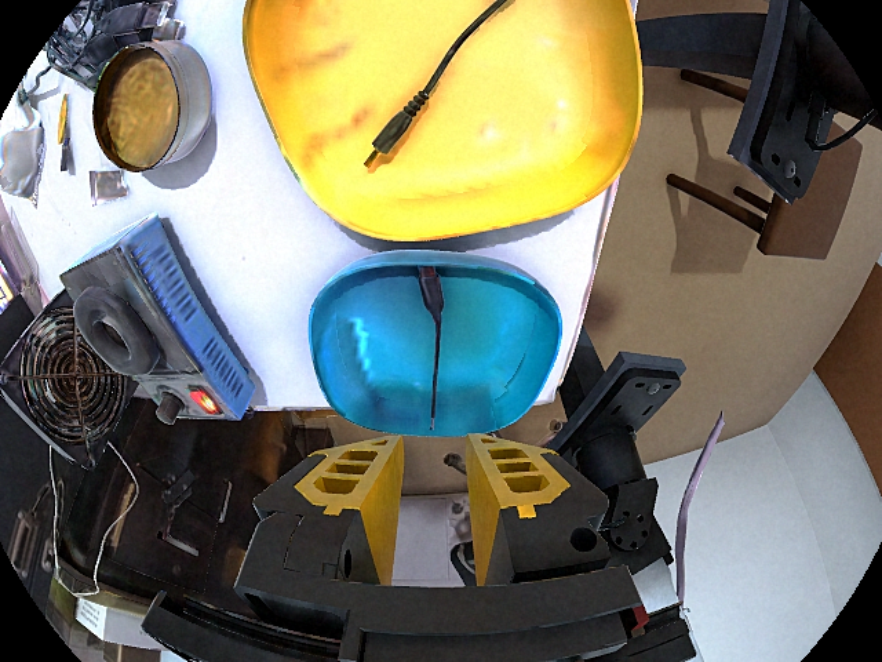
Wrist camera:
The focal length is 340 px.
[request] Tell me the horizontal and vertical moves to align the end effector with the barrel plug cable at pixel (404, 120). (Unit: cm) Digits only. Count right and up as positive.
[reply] -1.3, +12.8
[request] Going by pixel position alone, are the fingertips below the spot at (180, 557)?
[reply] no
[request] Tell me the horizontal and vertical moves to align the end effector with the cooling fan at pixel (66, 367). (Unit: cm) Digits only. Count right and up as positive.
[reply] -30.8, +0.7
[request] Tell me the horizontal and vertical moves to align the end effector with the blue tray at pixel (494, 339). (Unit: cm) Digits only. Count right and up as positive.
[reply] +3.6, +0.9
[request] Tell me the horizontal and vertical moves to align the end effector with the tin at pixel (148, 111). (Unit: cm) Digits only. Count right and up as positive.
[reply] -14.1, +15.6
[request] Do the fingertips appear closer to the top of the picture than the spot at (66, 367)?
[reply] no
